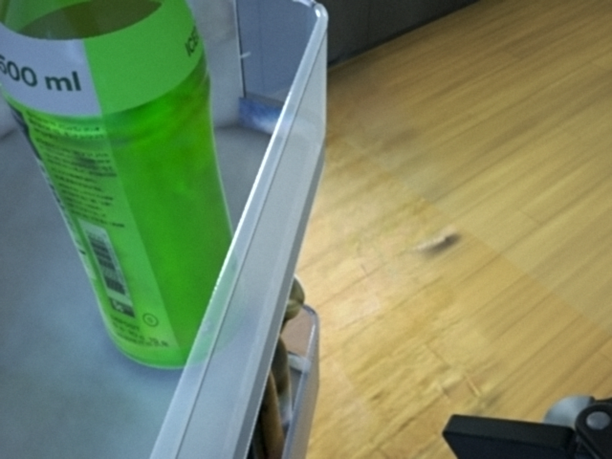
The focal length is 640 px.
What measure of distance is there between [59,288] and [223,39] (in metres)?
0.168

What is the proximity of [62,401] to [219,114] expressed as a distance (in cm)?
20.6

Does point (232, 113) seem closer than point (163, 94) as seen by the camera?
No

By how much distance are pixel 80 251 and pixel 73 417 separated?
87 millimetres

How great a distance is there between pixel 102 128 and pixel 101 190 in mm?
26

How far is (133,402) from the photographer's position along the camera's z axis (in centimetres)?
28.5

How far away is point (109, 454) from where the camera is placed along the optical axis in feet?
0.881

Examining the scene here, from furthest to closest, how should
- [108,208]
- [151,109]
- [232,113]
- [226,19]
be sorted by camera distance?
[232,113] > [226,19] > [108,208] > [151,109]

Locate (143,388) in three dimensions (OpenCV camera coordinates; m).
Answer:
(-0.073, 0.072, 0.290)

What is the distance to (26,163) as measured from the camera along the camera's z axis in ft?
1.307

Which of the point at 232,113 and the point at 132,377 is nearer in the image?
the point at 132,377

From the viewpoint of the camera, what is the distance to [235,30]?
0.375 metres

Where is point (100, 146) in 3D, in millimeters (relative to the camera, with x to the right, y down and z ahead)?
(-60, -24, 190)

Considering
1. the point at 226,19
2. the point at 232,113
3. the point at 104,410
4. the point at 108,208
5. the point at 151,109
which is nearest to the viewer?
the point at 151,109

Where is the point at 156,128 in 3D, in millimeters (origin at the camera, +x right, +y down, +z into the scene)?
(-45, -30, 193)

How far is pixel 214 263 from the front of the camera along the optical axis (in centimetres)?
25.3

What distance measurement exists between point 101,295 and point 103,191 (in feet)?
0.214

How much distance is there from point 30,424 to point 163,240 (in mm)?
120

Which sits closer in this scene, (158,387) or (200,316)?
(200,316)

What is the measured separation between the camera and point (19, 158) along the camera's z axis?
40.1cm

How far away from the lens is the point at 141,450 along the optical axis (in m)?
0.270

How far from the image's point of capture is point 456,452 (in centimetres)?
18.3

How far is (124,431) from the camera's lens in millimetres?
276
